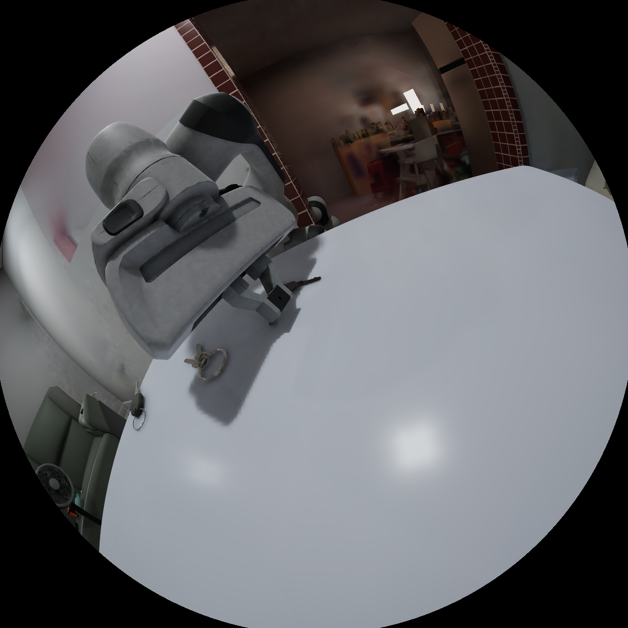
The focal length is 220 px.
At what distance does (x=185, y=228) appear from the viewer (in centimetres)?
14.3

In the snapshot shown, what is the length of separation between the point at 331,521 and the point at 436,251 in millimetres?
211

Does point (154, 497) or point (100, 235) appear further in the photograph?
point (154, 497)

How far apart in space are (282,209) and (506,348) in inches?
9.32

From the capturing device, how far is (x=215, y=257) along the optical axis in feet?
0.495

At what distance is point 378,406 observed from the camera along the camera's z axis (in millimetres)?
109

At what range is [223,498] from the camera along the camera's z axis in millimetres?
98

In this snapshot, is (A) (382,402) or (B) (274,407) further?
(B) (274,407)

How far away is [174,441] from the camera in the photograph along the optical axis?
15.0 centimetres

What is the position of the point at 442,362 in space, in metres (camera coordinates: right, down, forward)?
(0.072, 0.027, 0.107)

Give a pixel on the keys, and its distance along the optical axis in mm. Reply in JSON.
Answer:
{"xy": [200, 358], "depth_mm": 221}

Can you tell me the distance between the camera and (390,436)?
0.307ft

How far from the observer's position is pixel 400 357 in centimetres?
12.4

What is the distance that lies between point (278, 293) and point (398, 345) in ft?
0.351

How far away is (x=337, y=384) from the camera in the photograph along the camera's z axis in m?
0.131

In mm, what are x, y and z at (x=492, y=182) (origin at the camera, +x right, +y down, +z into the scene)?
(272, -200, 216)

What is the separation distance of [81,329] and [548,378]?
2.095 m

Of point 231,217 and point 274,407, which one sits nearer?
point 274,407
